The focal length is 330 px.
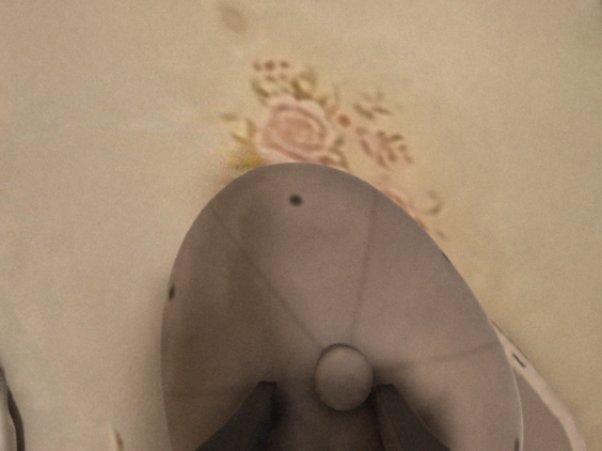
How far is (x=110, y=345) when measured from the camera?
0.23 metres

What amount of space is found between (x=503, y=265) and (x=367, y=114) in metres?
0.15

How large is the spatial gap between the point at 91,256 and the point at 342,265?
0.22 metres

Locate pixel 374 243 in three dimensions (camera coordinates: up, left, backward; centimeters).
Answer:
(-0.6, -2.5, -10.6)

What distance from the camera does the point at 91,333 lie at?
0.23m

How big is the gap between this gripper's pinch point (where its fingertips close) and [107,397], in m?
0.19

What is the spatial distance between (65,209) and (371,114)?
0.790ft

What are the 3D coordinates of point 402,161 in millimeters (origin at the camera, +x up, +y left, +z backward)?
(49, -78, -243)

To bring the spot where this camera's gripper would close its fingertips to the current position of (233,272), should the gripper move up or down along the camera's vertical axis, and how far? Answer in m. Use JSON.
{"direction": "up", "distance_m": 0.034}

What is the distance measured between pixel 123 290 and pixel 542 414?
0.28 m

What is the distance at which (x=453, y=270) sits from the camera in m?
0.11

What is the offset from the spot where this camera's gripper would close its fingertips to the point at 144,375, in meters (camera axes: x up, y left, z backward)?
(-0.051, 0.111, -0.123)

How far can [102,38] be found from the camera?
287 millimetres

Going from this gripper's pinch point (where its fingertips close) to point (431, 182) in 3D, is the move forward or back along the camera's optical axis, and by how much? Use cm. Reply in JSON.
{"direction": "forward", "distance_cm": 13.7}

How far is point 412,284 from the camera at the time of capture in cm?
9.7

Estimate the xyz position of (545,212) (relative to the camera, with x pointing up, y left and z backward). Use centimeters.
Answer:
(0.9, -18.0, -22.7)

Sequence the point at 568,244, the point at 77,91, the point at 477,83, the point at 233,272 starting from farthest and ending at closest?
the point at 77,91 → the point at 477,83 → the point at 568,244 → the point at 233,272

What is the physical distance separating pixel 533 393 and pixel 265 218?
18.8cm

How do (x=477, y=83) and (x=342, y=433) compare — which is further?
(x=477, y=83)

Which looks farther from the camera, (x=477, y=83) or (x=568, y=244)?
(x=477, y=83)

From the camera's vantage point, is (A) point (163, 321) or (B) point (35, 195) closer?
(A) point (163, 321)

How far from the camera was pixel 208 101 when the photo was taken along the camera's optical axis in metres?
0.27

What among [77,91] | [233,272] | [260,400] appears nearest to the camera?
[260,400]

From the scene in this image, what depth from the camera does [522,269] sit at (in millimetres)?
220

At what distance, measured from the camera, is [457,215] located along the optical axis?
23.1 centimetres

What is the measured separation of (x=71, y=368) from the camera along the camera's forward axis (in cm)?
22.9
